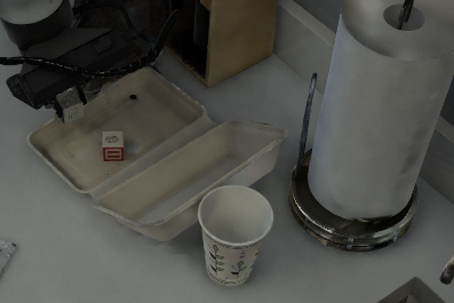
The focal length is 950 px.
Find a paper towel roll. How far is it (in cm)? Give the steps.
Location: (372, 198)
Opposite edges: (308, 95), (433, 131)
Size in pixels = sqrt((433 - 308)^2 + (131 - 95)^2) = 130 px
Real size ≈ 14.8 cm
Depth = focal length * real size / size in pixels = 950 * 14.8 / 130 = 108.2 cm
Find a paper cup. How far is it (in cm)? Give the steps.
Location: (238, 214)
Opposite edges: (199, 219), (260, 248)
Size in pixels = sqrt((260 - 199)^2 + (248 - 219)^2) = 68 px
Real size ≈ 8.3 cm
Depth = focal length * real size / size in pixels = 950 * 8.3 / 68 = 116.0 cm
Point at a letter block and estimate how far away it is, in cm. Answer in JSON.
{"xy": [65, 102], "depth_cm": 131.6}
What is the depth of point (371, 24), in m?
1.039
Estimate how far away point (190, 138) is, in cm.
133.2
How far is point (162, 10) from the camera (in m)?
1.391
